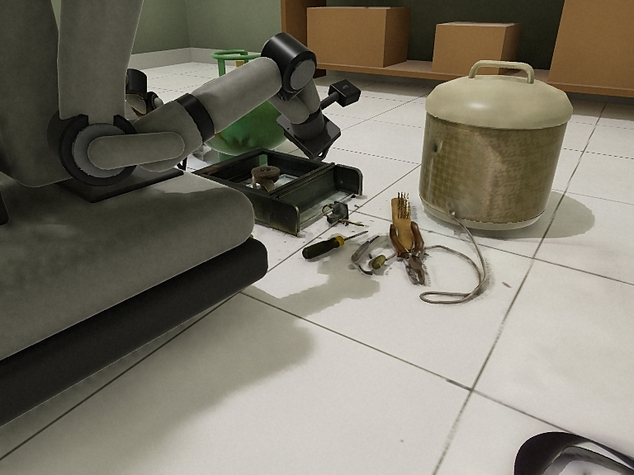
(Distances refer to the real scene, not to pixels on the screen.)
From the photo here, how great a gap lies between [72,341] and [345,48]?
2.169 metres

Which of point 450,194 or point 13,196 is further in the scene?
point 450,194

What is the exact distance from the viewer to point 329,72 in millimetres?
2857

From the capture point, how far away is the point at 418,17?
244.6 cm

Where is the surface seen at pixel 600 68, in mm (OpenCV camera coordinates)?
(1094, -651, 1799)

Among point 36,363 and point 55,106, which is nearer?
point 36,363

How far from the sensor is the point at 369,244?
3.068 ft

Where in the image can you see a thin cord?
(479, 286)

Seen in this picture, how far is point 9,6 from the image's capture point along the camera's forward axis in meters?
0.508

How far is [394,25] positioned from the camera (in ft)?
7.457

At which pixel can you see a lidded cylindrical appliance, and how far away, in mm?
[480, 143], 890 mm

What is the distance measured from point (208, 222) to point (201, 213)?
15mm

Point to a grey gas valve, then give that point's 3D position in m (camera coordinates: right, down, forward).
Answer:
[338, 209], at (0.047, -0.061, 1.033)

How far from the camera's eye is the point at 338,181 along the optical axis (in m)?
1.190

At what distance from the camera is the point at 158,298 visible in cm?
59.3

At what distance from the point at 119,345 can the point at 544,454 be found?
1.622ft

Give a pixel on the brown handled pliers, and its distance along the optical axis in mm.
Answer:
(413, 258), 876 mm

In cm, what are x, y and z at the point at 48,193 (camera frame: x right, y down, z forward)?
(-38.3, -6.3, 66.4)

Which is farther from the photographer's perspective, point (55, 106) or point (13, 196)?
point (13, 196)

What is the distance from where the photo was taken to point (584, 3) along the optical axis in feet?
5.736

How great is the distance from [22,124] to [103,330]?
0.262 meters
